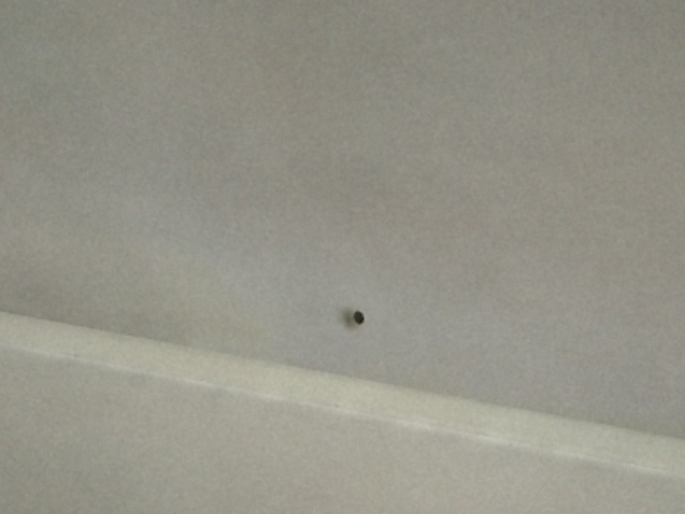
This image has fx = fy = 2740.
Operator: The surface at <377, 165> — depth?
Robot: Looks like 72.1 centimeters.
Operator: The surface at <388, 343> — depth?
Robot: Looks like 74.1 centimeters.
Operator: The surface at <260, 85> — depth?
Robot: Looks like 72.9 centimeters.
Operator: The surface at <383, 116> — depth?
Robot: Looks like 71.4 centimeters.
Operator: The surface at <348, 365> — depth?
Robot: Looks like 75.0 centimeters.
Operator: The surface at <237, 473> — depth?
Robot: Looks like 76.1 centimeters.
